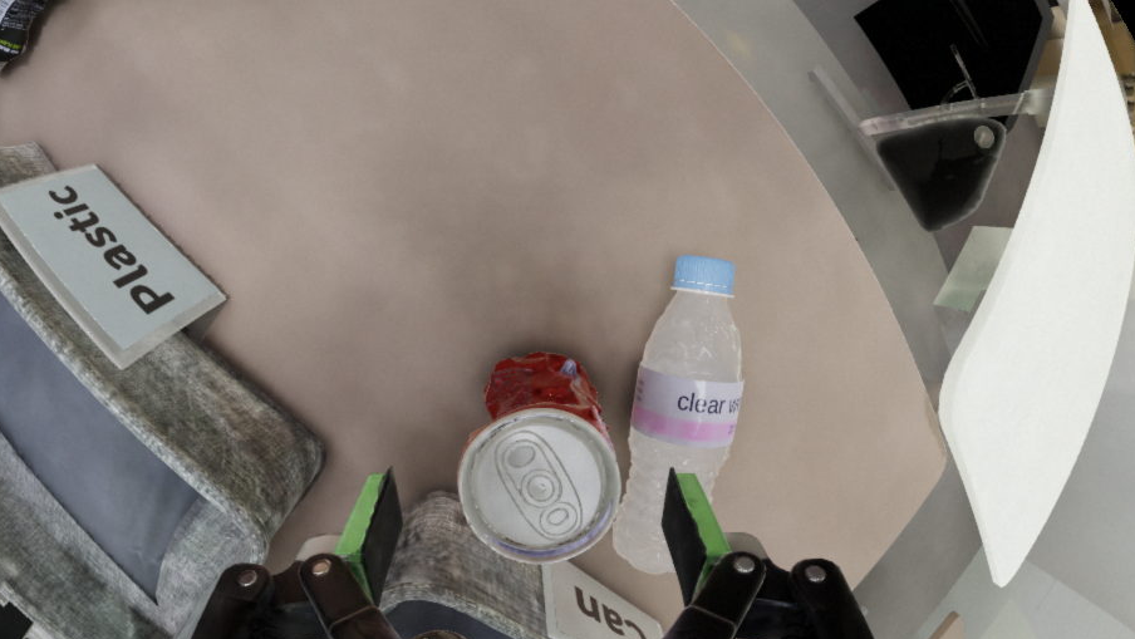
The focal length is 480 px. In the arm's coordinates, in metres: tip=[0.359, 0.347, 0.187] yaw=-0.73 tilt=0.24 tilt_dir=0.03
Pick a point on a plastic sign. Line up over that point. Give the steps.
Plastic sign: at (109, 240)
Spot straight below the gripper: (496, 395)
Gap right in the picture ≈ -0.190 m
Gap up in the picture ≈ 0.096 m
Picture right, in the arm's axes = (cos(yaw), sin(yaw)) = (cos(-0.73), sin(-0.73)) = (0.745, -0.667)
Picture up, in the arm's axes = (-sin(yaw), cos(yaw)) = (0.667, 0.745)
Move = gap right × picture right + gap up × picture up = -0.190 × (0.745, -0.667) + 0.096 × (0.667, 0.745) = (-0.078, 0.198) m
New position = tip + move = (0.359, 0.347) + (-0.078, 0.198) = (0.281, 0.545) m
Distance to move = √((-0.078)² + 0.198²) = 0.213 m
Lined up before the move (within 0.02 m)? 0.213 ≥ 0.02, so no
